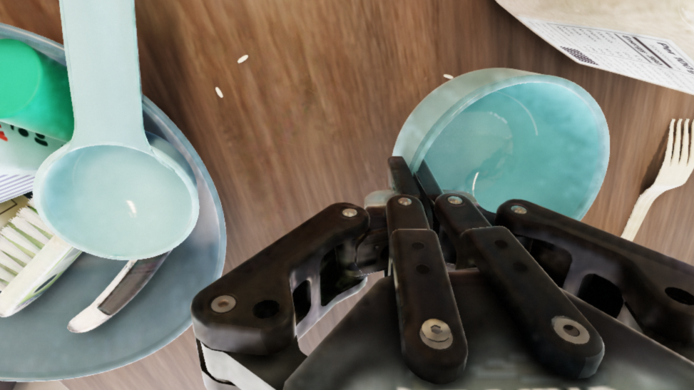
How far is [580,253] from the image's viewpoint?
0.363 feet

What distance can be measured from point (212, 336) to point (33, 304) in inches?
8.14

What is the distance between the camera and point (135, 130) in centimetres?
15.2

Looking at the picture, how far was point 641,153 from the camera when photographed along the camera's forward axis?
11.68 inches

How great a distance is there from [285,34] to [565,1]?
0.130 metres

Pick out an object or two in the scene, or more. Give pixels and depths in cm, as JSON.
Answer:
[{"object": "cream fork", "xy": [666, 174], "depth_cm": 29.4}, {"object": "small teal measuring cup", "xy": [78, 186], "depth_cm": 18.3}]

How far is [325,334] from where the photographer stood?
324 mm

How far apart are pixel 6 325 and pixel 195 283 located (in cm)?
10.4

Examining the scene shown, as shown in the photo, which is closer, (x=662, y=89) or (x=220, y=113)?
(x=220, y=113)

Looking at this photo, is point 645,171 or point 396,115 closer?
point 396,115

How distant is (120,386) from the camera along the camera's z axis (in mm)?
308

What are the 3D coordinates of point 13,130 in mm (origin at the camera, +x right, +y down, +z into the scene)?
(-131, -25, 158)

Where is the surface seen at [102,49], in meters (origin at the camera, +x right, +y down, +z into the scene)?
(-0.084, -0.050, 0.138)

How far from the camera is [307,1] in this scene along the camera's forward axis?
206 millimetres

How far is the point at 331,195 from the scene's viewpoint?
26.3 cm

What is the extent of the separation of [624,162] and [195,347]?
0.346 meters

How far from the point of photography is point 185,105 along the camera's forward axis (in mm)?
219

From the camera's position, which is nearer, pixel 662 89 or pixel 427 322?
pixel 427 322
